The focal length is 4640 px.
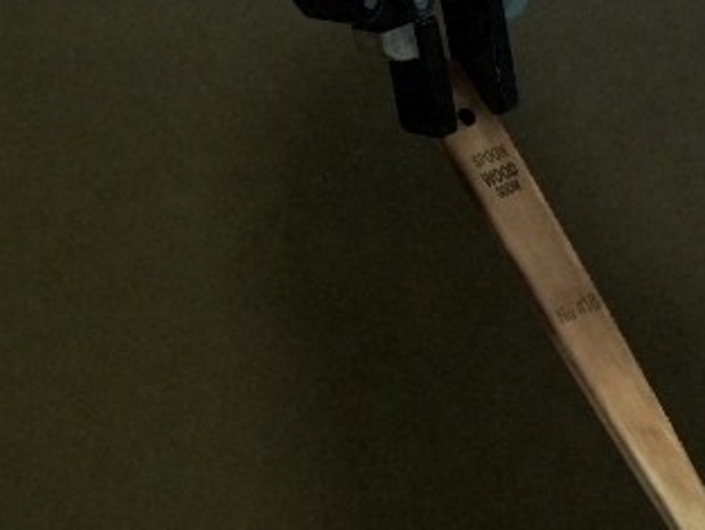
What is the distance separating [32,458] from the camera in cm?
183.9

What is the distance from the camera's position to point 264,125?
1.823 meters

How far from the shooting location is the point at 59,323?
1.831 m

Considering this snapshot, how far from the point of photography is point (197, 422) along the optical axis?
6.042 ft

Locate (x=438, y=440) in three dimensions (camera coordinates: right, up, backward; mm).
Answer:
(34, -70, -1850)

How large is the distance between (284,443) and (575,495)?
11.9cm

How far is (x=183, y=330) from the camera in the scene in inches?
72.23

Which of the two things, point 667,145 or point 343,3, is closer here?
point 343,3

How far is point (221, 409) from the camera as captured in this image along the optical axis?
184.1 cm

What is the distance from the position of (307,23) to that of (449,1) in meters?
0.386

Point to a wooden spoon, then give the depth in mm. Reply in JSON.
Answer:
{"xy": [483, 172], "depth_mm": 1427}

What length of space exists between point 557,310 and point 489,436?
1.436 feet

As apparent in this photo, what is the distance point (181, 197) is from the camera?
5.989 ft

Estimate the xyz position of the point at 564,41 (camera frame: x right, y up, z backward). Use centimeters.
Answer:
(8.3, 8.8, -182.6)

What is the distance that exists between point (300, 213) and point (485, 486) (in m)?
0.133

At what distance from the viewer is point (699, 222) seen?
1843 mm
